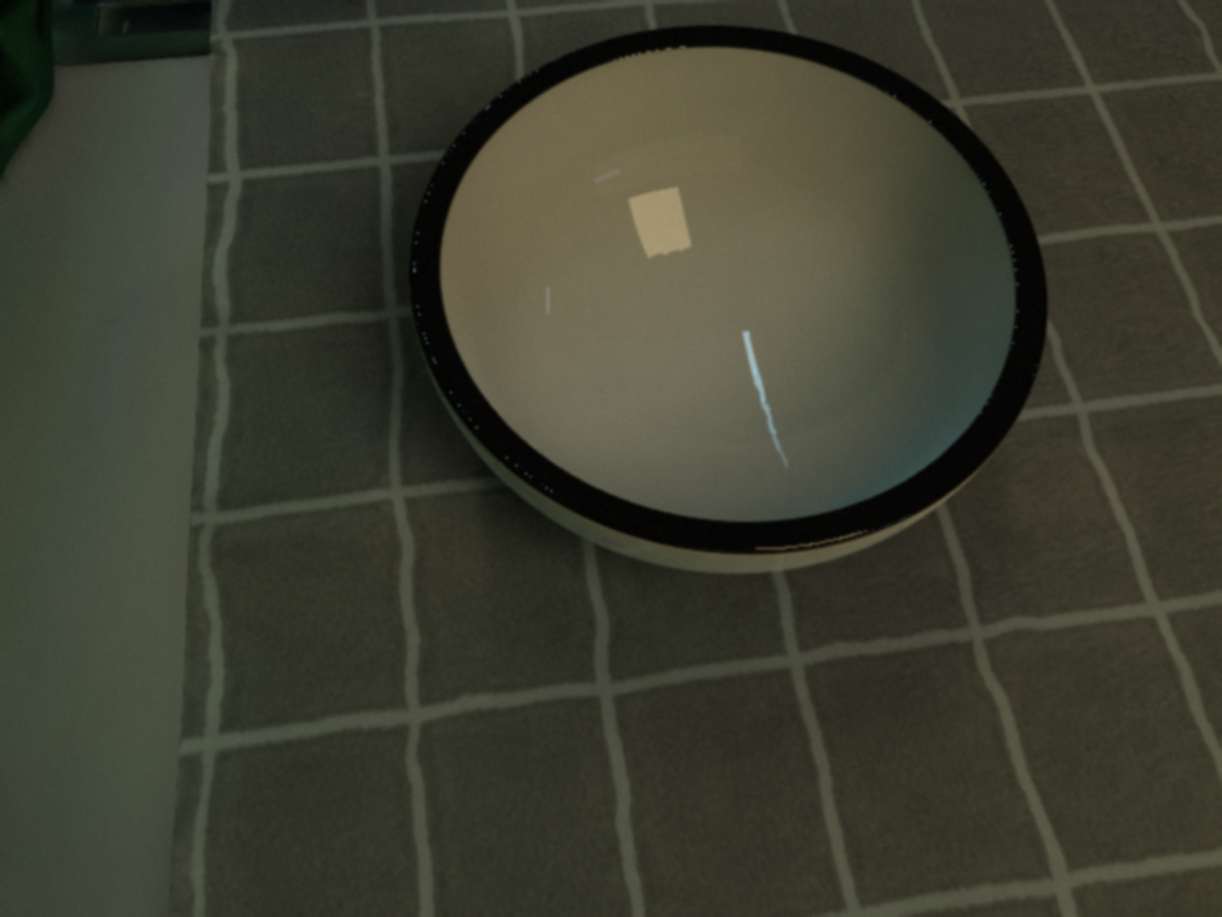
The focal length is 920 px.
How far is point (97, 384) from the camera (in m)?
0.211
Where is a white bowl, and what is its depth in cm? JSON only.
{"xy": [707, 266], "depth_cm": 21.1}
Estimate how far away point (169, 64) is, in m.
0.252
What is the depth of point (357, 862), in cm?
17.0
